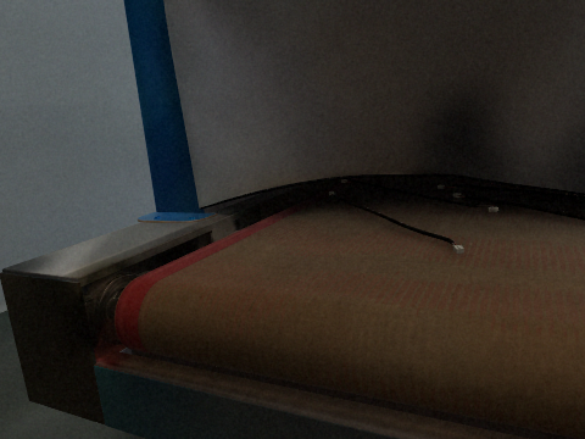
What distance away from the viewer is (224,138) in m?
0.466

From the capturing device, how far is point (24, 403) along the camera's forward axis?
1242mm

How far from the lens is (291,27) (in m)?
0.417

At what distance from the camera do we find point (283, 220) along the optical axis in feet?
1.597

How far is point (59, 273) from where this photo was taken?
33.0 centimetres

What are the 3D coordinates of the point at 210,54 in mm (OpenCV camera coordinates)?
(-79, -158, 444)

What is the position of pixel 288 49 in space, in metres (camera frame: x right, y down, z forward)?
(-0.004, -0.156, 0.427)

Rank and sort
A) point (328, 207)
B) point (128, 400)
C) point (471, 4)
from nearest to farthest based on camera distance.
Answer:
point (128, 400) < point (471, 4) < point (328, 207)

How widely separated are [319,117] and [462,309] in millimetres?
267

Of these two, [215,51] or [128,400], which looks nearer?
[128,400]

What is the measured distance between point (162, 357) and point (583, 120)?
36.5 cm

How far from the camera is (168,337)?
29.5 centimetres

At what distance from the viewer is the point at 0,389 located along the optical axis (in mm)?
1318

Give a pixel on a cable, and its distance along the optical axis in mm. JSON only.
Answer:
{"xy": [457, 248], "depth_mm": 328}

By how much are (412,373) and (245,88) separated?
31.5 cm

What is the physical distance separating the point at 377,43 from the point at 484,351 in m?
0.284

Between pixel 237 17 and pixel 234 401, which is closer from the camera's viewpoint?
pixel 234 401

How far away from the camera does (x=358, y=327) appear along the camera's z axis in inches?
9.62
